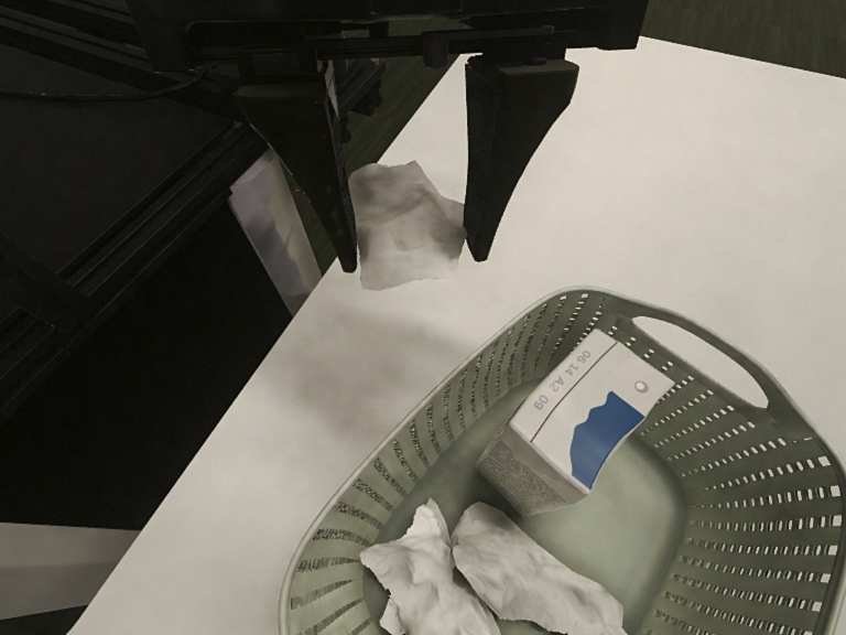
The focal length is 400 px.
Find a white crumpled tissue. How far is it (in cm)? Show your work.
Pixel: (527, 573)
Edge pixels: (511, 619), (555, 559)
Apparent size = sqrt((555 - 511)**2 + (619 - 559)**2) = 74 px
Actual size ~ 3.8 cm
Depth = focal length * actual size / apparent size = 400 * 3.8 / 74 = 20.5 cm
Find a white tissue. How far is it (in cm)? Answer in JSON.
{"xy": [399, 229], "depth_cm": 17.2}
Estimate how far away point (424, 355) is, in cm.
29.0
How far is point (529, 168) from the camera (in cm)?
39.0
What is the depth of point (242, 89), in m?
0.11
